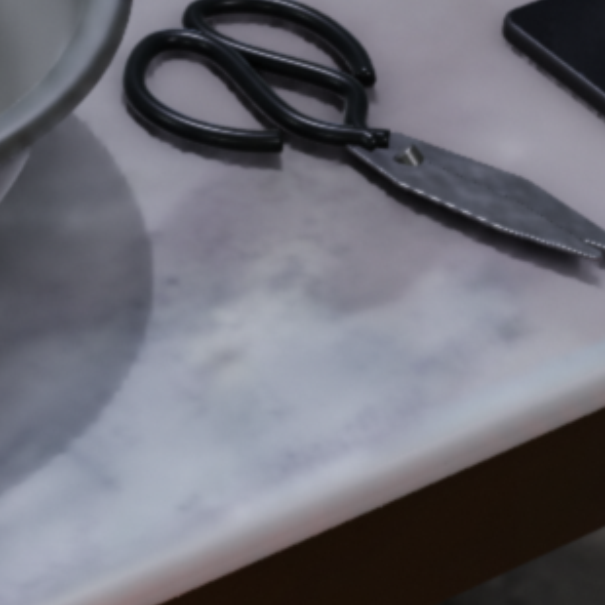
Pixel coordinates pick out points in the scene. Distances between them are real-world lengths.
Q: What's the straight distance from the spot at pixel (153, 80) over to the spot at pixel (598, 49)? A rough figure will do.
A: They're about 0.2 m apart.
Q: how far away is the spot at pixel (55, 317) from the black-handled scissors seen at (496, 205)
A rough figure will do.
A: I get 0.2 m.
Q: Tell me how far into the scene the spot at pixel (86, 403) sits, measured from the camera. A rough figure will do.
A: I'd say 1.4 m.
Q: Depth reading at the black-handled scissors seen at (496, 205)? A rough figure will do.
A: The depth is 1.5 m.
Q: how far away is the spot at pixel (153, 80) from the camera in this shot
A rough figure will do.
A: It's roughly 1.6 m from the lens.
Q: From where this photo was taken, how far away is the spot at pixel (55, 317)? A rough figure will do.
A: Looks like 1.5 m.
